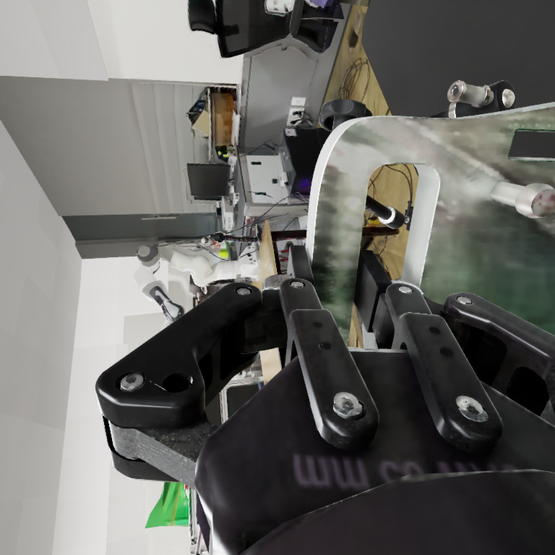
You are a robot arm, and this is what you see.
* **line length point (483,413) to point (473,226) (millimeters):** 99
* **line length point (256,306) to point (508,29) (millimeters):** 576
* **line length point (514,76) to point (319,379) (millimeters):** 564
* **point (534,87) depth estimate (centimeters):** 44
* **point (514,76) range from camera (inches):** 18
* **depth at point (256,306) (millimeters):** 116
